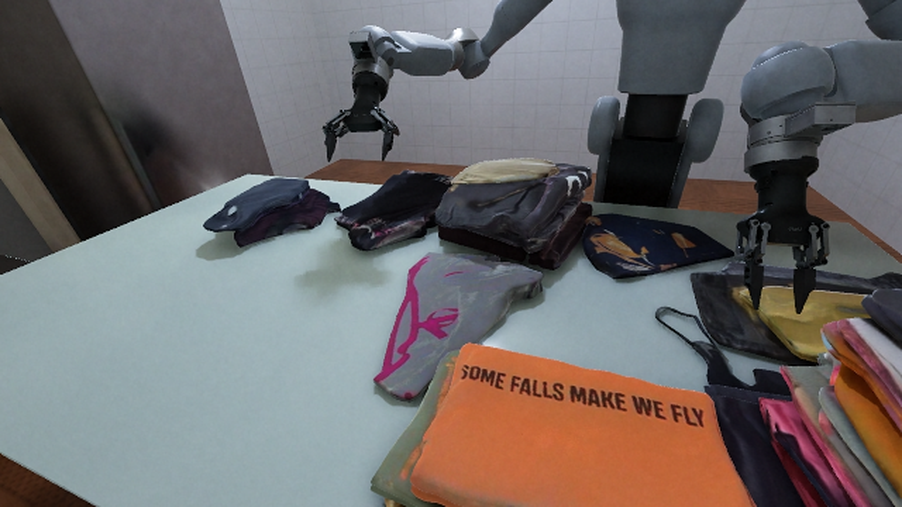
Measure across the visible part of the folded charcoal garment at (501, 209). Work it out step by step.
Actual span ~ 30.1 cm
Edges: (435, 222), (579, 194)
Span in pixels = sqrt((579 - 435)**2 + (222 - 194)**2) = 147 px
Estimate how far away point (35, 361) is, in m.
0.529
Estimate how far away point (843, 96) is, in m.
0.489
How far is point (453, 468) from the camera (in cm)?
30.4
